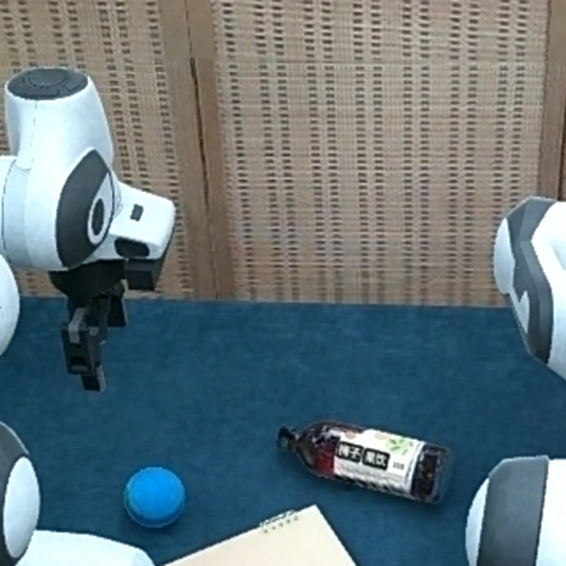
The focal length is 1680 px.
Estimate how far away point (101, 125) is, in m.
1.471
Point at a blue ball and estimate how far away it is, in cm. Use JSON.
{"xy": [153, 494], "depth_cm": 186.1}
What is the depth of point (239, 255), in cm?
245.7
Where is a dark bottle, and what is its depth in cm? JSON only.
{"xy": [413, 480], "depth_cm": 189.7}
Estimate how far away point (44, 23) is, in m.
2.168
